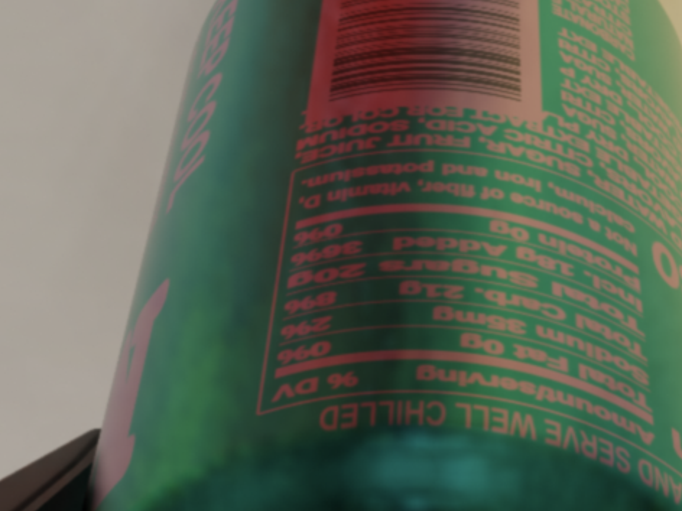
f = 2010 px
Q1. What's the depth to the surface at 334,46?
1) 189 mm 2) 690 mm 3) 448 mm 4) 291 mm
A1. 1

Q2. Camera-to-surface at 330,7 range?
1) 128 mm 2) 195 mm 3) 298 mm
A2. 2

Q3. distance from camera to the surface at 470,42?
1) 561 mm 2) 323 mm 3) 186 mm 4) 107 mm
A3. 3

